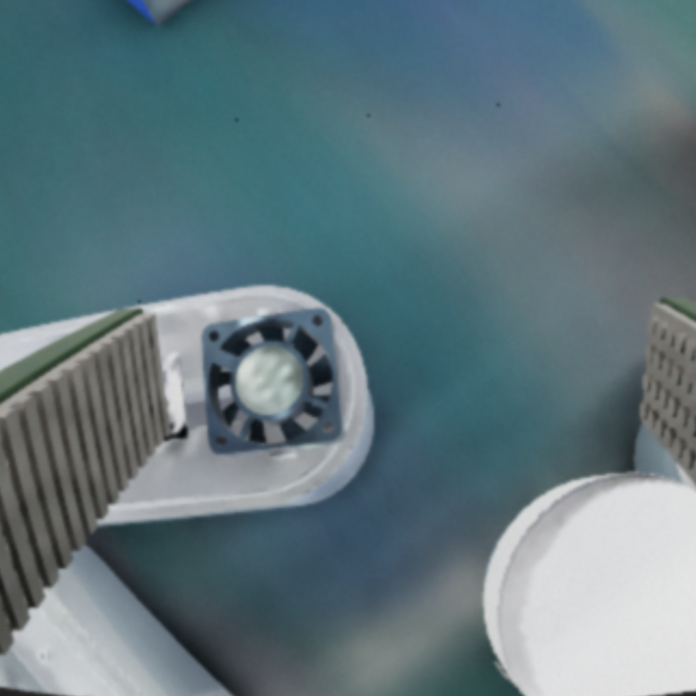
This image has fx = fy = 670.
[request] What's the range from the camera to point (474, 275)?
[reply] 26.5cm.
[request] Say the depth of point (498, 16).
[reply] 29.8cm.
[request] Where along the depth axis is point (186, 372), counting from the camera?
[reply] 20.4cm.
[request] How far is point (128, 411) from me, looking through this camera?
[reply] 10.1cm.
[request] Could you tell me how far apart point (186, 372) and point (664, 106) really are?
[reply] 24.2cm.
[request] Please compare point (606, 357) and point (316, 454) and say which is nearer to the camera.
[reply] Point (316, 454).
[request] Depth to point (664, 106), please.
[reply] 27.7cm.
